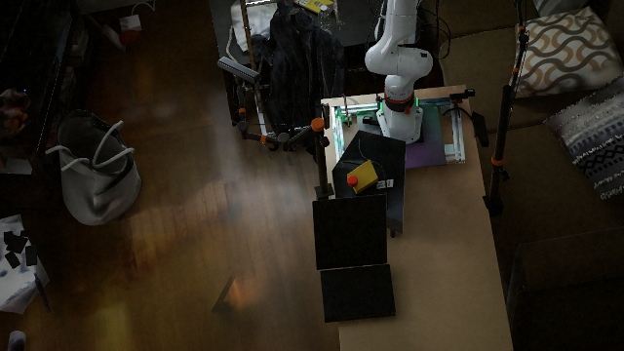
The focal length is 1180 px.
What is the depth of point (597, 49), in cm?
504.1
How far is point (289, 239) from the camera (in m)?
5.391
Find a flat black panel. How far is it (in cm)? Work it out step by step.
Location: (338, 247)
Edge pixels: (315, 260), (386, 254)
Size in pixels = √((386 - 315)² + (260 - 254)²) = 71 px
Real size ≈ 26.4 cm
Distance from the camera = focal length × real size / size in pixels = 1180 × 26.4 / 71 = 438.8 cm
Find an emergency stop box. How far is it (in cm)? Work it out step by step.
Location: (359, 180)
Edge pixels: (356, 168), (369, 188)
Size in pixels = √((369 - 356)² + (188 - 168)²) = 24 px
Real size ≈ 9.2 cm
Distance from the camera = focal length × real size / size in pixels = 1180 × 9.2 / 24 = 452.3 cm
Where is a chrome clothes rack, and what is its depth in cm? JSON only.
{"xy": [253, 65], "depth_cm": 534.1}
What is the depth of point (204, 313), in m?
5.209
